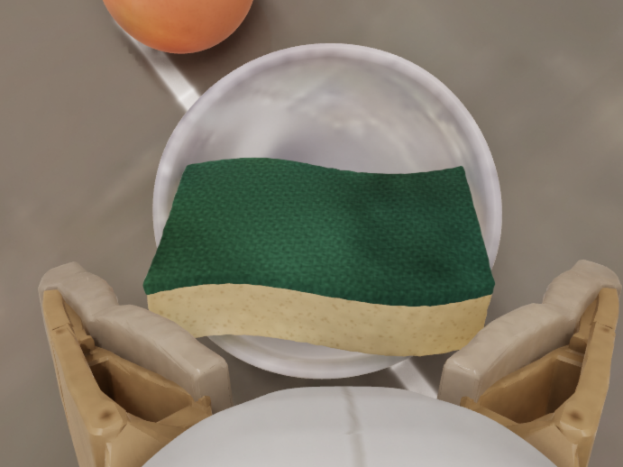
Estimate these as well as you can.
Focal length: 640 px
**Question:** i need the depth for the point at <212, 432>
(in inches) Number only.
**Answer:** 4.1

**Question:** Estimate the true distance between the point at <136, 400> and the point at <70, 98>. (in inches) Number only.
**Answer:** 8.5

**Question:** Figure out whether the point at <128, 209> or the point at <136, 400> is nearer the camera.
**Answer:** point at <136, 400>

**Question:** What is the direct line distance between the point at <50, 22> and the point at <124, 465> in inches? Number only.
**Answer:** 11.0

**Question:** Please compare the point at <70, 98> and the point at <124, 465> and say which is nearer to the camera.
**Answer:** point at <124, 465>

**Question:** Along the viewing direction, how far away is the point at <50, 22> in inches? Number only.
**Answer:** 13.0

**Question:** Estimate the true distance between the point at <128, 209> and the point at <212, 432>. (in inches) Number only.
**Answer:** 8.7

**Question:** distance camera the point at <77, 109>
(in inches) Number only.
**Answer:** 12.6

